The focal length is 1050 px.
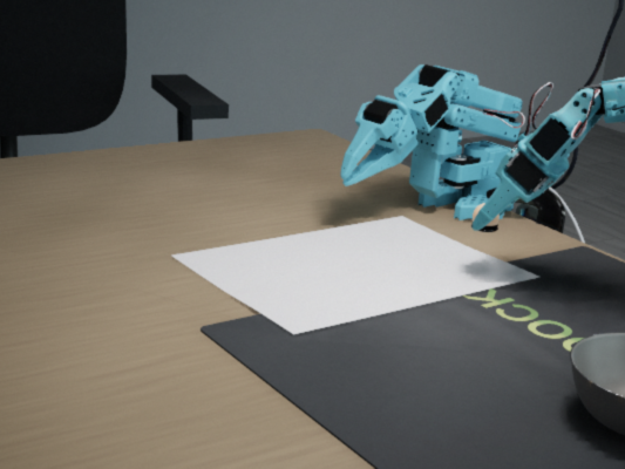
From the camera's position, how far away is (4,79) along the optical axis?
2.03 metres

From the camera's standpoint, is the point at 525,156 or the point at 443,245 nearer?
the point at 525,156

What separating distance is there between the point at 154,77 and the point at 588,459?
4.856ft

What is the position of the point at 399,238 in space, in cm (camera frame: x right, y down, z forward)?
(9.4, 0.4, 113.4)

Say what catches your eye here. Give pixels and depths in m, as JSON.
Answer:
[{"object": "white paper sheet", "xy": [367, 287], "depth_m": 0.992}]

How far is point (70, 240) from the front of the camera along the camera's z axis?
1063 mm

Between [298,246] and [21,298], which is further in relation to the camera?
[298,246]

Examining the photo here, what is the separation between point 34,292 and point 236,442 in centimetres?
30.4

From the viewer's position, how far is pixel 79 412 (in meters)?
0.75

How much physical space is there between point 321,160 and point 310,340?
1.851 feet

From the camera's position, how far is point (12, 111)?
2051 mm

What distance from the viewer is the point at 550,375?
0.85m

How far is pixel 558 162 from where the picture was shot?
0.98 m

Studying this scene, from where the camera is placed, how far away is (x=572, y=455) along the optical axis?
0.73 metres

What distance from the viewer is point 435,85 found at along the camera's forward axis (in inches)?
45.12

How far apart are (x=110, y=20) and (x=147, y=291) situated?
1.26 m

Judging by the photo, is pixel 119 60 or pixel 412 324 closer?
pixel 412 324

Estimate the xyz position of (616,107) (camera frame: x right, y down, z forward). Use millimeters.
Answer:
(263, -110, 909)
